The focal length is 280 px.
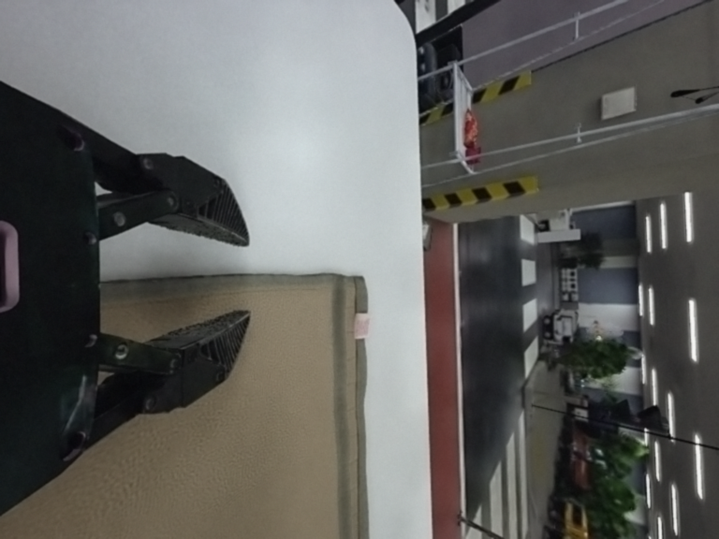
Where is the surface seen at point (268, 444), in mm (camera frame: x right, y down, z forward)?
(-73, 140, 228)

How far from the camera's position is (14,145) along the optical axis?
0.177 ft

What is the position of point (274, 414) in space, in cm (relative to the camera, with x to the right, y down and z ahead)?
(-6.9, 11.9, 23.3)

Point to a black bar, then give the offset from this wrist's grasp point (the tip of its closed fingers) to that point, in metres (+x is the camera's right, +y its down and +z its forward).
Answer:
(450, 20), offset (0.550, -1.288, 1.260)

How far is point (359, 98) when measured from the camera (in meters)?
0.346

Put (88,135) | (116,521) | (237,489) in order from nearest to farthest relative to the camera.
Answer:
1. (88,135)
2. (116,521)
3. (237,489)

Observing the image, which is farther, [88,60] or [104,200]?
[88,60]

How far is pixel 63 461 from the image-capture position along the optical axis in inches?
2.42

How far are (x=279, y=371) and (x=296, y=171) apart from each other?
18.1cm

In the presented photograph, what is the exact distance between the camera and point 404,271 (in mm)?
420

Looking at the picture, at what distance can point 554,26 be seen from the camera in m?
1.340

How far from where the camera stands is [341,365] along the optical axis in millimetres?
294

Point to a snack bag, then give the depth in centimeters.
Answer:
(473, 131), 167.1 centimeters

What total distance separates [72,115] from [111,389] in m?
0.154

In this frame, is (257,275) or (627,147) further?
(627,147)

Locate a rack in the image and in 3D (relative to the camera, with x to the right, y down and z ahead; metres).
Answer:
[465, 102], at (0.643, -1.012, 1.719)

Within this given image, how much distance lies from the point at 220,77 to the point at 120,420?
0.760 ft

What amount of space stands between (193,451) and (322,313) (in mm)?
138

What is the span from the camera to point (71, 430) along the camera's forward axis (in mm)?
63

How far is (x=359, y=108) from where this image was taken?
34.5 centimetres
